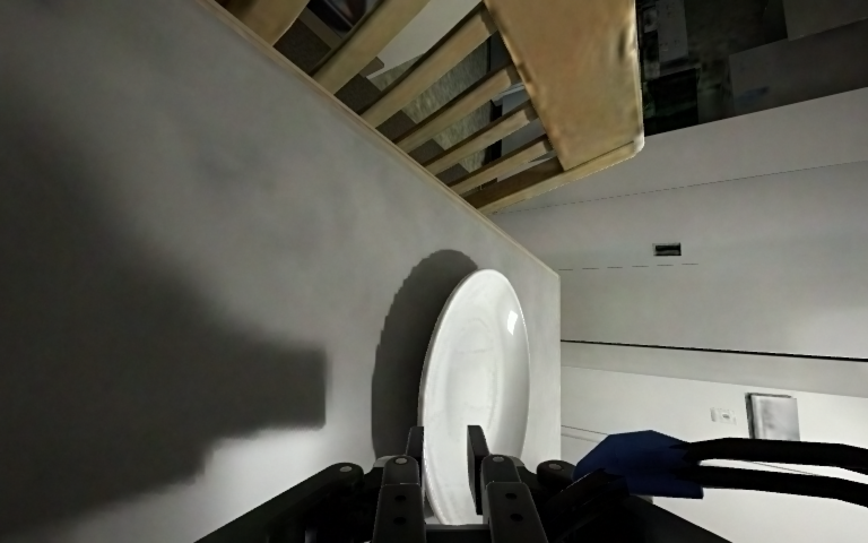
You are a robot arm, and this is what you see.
In order to align with the chair located at (570, 68), should the arm translate left or right? Format: JSON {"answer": "right"}
How much should the claw move across and up or down to aim at pixel (608, 156) (millimetres)? Format: JSON Positive means right and up. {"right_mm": 218, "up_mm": 259}
Is pixel (479, 286) left or right of the gripper, and by how much (millimetres)? Format: JSON Positive means right. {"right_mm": 32}
What's the distance from the claw tips to pixel (480, 296) (millimetres)? Format: JSON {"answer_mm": 144}
